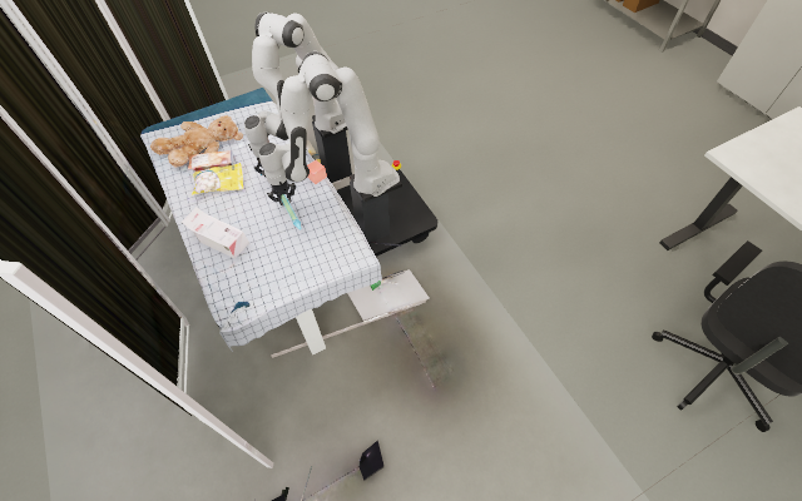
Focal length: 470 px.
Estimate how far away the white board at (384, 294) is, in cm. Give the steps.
Physical size ~ 39.8 cm
Edge pixels: (354, 305), (419, 284)
Apparent size = sqrt((419 - 354)**2 + (305 - 284)**2) = 68 px
Distance = focal length * physical size / apparent size = 470 * 39.8 / 68 = 275.1 cm
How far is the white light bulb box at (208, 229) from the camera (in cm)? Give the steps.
Physical size ~ 29.4 cm
Edge pixels: (185, 217), (244, 248)
Apparent size = sqrt((244 - 185)**2 + (248 - 217)**2) = 67 px
Distance = focal length * physical size / apparent size = 470 * 29.4 / 67 = 206.2 cm
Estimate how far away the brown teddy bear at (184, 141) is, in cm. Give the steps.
Physical size ~ 41.1 cm
Edge pixels: (157, 153), (234, 122)
Apparent size = sqrt((234 - 157)**2 + (153 - 122)**2) = 83 px
Distance = focal length * physical size / apparent size = 470 * 41.1 / 83 = 232.7 cm
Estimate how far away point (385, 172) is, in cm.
221.5
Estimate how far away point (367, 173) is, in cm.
215.5
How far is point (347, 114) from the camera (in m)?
1.873
